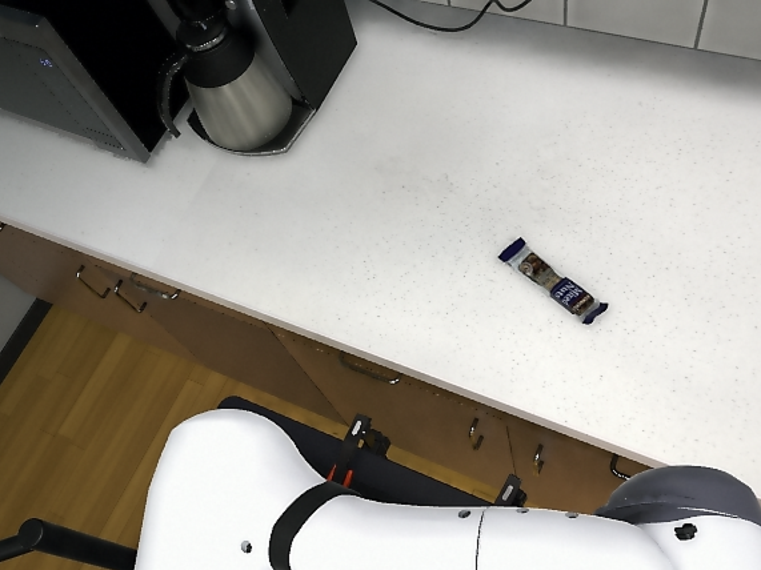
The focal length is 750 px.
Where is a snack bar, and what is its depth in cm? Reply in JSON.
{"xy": [575, 301], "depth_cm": 99.1}
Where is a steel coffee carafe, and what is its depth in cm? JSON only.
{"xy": [220, 75], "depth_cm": 111.2}
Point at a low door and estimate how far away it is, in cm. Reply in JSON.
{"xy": [271, 361], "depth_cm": 155.3}
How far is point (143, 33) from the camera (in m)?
1.150
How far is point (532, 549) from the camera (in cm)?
42.4
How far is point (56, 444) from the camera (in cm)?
210.5
